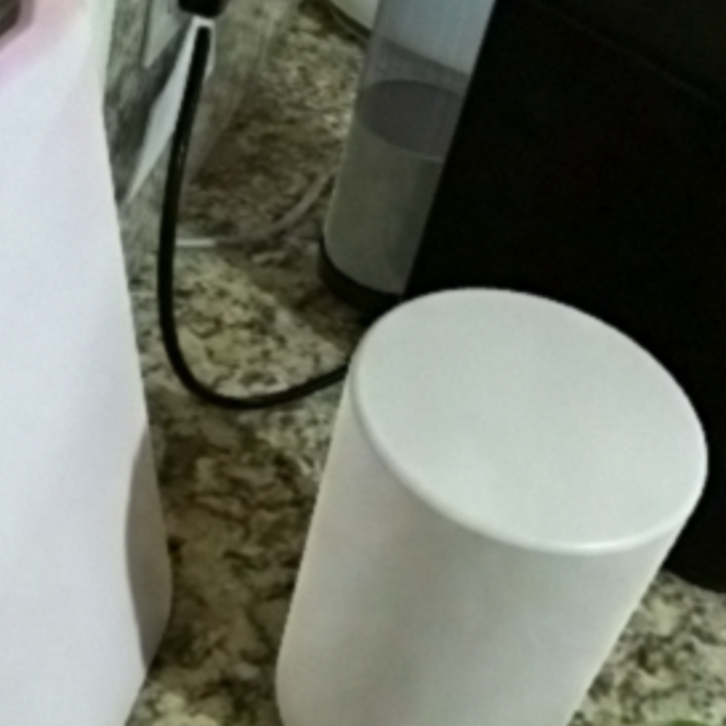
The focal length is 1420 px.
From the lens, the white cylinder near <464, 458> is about 46.9 centimeters away.
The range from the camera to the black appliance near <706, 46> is 57.5 centimeters.
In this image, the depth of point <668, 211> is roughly 61.0 centimeters.
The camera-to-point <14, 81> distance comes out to 42.8 centimeters.
